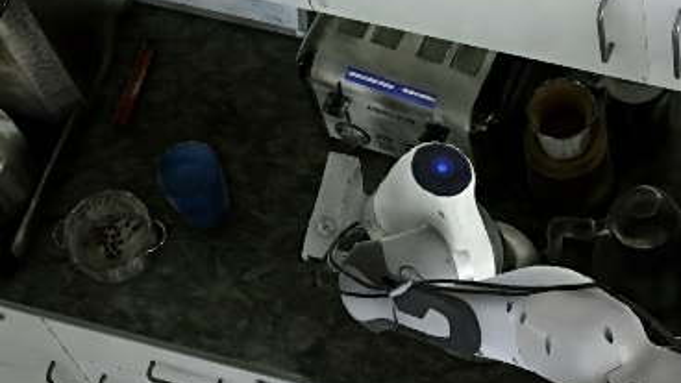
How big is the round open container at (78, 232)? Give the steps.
Real size ≈ 12.5 cm
Edges: (79, 202), (144, 267)
Size in the image = sqrt((144 - 79)^2 + (267 - 202)^2) = 92 px
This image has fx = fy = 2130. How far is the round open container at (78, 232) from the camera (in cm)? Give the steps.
Distance = focal length * real size / size in the image = 2130 * 12.5 / 92 = 289.4 cm
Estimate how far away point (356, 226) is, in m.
2.47
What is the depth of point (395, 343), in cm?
277.5
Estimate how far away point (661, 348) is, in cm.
208.5
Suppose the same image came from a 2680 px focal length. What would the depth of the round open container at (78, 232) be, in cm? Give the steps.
Distance = focal length * real size / size in the image = 2680 * 12.5 / 92 = 364.1 cm
